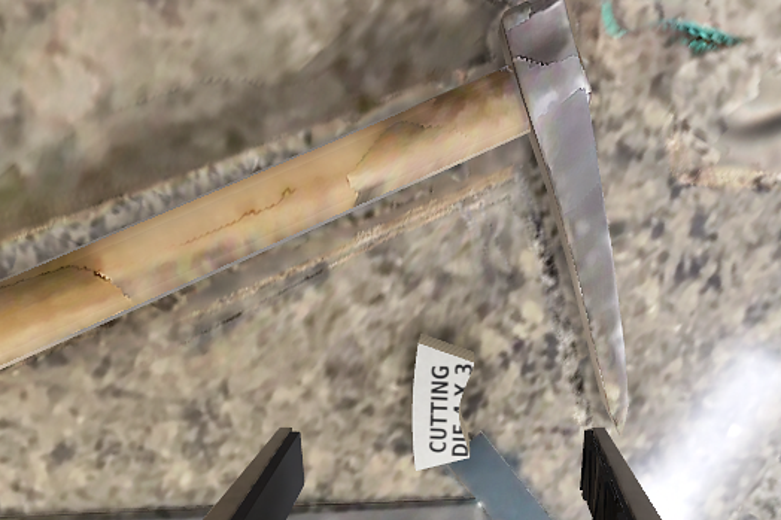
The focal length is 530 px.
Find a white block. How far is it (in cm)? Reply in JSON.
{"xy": [440, 380], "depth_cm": 20.4}
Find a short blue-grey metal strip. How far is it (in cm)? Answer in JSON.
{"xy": [503, 495], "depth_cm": 22.7}
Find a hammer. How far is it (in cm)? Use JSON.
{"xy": [33, 306], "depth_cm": 18.7}
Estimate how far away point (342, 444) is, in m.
0.23
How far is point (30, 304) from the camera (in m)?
0.19
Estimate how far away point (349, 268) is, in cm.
20.6
